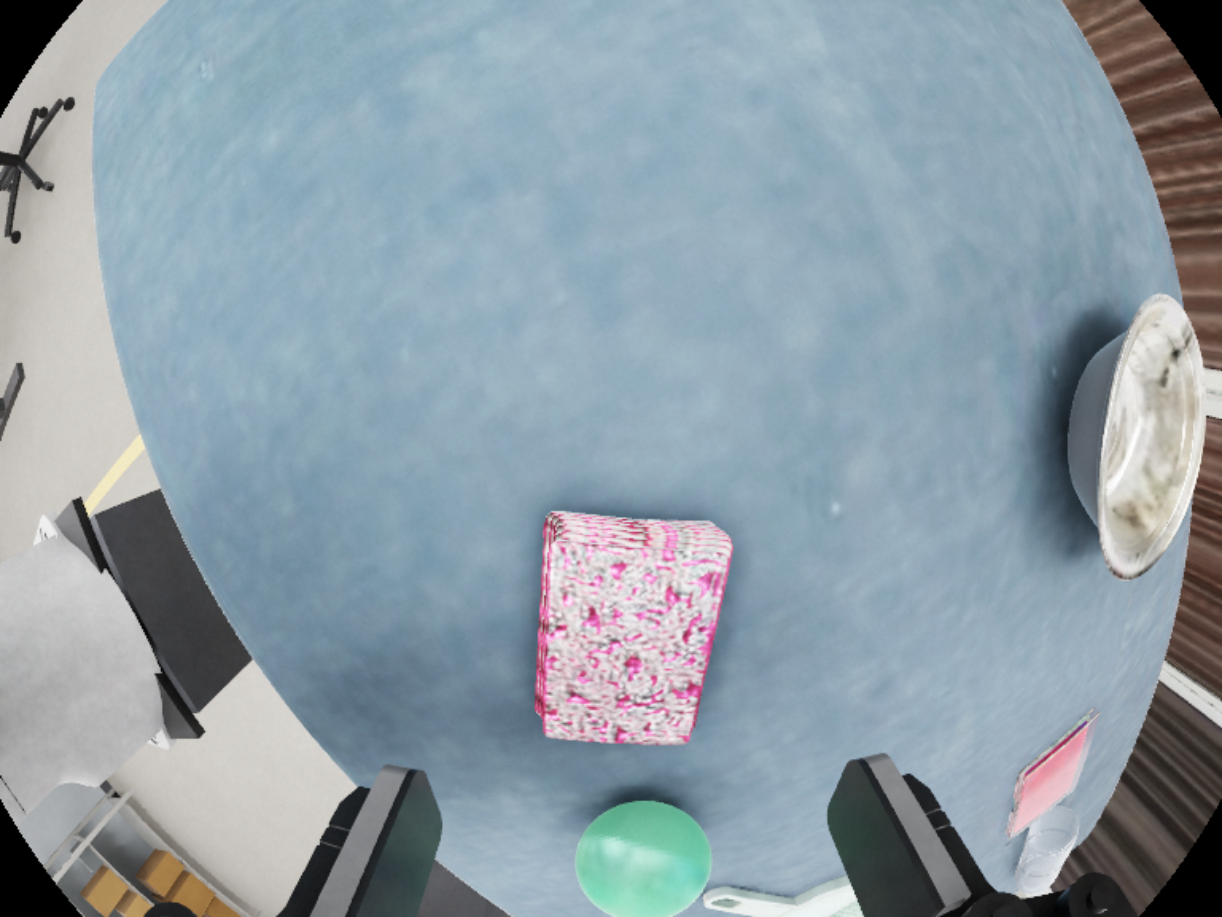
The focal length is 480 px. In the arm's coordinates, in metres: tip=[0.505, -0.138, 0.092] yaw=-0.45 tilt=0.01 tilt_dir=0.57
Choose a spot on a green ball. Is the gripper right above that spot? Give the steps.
Green ball: at (657, 858)
Spot straight below the gripper: (625, 600)
Error right in the picture ≈ 0.013 m
Error up in the picture ≈ -0.112 m
Picture right, in the arm's axes = (cos(yaw), sin(yaw)) = (cos(-0.45), sin(-0.45)) = (0.900, -0.435)
Picture up, in the arm's axes = (-sin(yaw), cos(yaw)) = (0.435, 0.900)
Move = error right · picture right + error up · picture up = 0.013 · (0.900, -0.435) + (-0.112) · (0.435, 0.900) = (-0.037, -0.106) m
Target = tip + move = (0.505, -0.138) + (-0.037, -0.106) = (0.468, -0.244) m
Length of the move = √((-0.037)² + (-0.106)²) = 0.112 m
Lined up (within 0.02 m)? 0.112 ≥ 0.02, so no
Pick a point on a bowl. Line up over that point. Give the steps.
Bowl: at (1140, 381)
Spot straight below the gripper: (625, 600)
Error right in the picture ≈ 0.285 m
Error up in the picture ≈ 0.089 m
Picture right, in the arm's axes = (cos(yaw), sin(yaw)) = (cos(-0.45), sin(-0.45)) = (0.900, -0.435)
Picture up, in the arm's axes = (-sin(yaw), cos(yaw)) = (0.435, 0.900)
Move = error right · picture right + error up · picture up = 0.285 · (0.900, -0.435) + 0.089 · (0.435, 0.900) = (0.295, -0.044) m
Target = tip + move = (0.505, -0.138) + (0.295, -0.044) = (0.800, -0.182) m
Length of the move = √(0.295² + (-0.044)²) = 0.298 m
Lined up before moving (within 0.02 m)? 0.298 ≥ 0.02, so no
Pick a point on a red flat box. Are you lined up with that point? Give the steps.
Red flat box: at (1035, 801)
Spot straight below the gripper: (625, 600)
Error right in the picture ≈ 0.349 m
Error up in the picture ≈ -0.249 m
Picture right, in the arm's axes = (cos(yaw), sin(yaw)) = (cos(-0.45), sin(-0.45)) = (0.900, -0.435)
Picture up, in the arm's axes = (-sin(yaw), cos(yaw)) = (0.435, 0.900)
Move = error right · picture right + error up · picture up = 0.349 · (0.900, -0.435) + (-0.249) · (0.435, 0.900) = (0.206, -0.376) m
Target = tip + move = (0.505, -0.138) + (0.206, -0.376) = (0.711, -0.514) m
Length of the move = √(0.206² + (-0.376)²) = 0.429 m
Lined up (within 0.02 m)? 0.429 ≥ 0.02, so no
